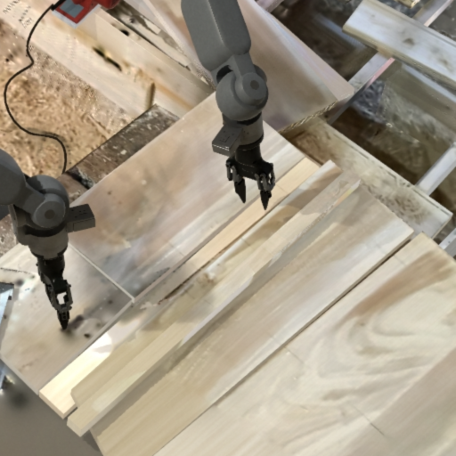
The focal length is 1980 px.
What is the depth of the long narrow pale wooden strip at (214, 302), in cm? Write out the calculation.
True size ≈ 4.1 cm
Edge pixels: (206, 294), (220, 309)
Size in the image = √((220 − 206)² + (309 − 294)²) = 21 px
Distance = focal length × true size / size in the image = 1980 × 4.1 / 21 = 386.6 cm
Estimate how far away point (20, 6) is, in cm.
503.8
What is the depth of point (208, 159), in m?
4.03
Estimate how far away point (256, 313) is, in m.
3.81
